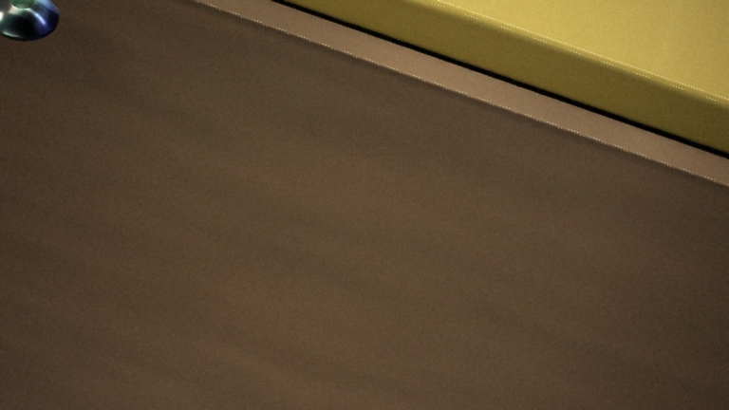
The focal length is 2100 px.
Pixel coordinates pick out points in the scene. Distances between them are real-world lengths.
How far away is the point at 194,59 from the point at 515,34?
0.151 feet

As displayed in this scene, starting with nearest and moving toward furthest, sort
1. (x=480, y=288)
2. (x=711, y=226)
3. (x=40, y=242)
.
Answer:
(x=711, y=226), (x=480, y=288), (x=40, y=242)

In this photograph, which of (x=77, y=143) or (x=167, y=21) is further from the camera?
(x=77, y=143)

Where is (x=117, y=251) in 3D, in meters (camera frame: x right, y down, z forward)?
(-0.039, 0.007, 0.330)

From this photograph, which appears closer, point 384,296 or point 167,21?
point 167,21

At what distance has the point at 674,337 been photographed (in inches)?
12.11

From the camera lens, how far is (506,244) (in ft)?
1.00

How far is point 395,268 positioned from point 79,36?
58 mm

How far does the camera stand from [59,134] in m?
0.32

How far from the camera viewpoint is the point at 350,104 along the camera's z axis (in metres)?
0.30

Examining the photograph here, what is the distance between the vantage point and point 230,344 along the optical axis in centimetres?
33.6

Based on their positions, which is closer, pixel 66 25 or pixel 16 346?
pixel 66 25

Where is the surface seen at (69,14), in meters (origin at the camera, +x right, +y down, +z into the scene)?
(-0.042, -0.027, 0.299)

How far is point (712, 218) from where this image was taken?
290 millimetres

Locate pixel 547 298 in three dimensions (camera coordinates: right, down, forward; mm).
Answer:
(27, 14, 310)

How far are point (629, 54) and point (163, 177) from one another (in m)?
0.07

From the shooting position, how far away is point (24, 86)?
1.022ft

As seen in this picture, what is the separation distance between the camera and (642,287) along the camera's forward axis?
303mm

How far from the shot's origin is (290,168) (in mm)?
307

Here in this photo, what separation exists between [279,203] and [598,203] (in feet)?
0.16

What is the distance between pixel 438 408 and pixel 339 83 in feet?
0.21

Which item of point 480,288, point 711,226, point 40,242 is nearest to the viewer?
point 711,226
